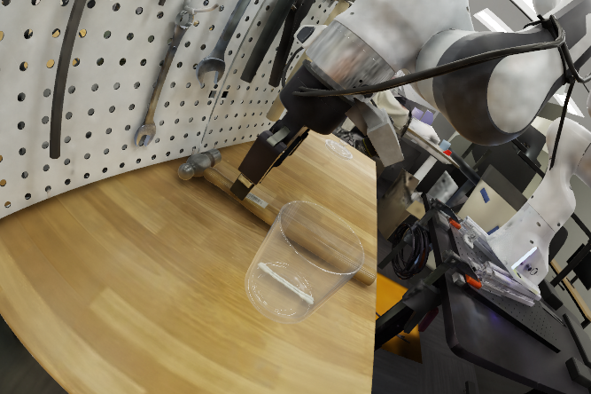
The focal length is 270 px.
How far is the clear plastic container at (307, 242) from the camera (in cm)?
27.0
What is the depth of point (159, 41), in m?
0.203
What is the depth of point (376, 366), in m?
1.101
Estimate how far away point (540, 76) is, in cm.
15.2
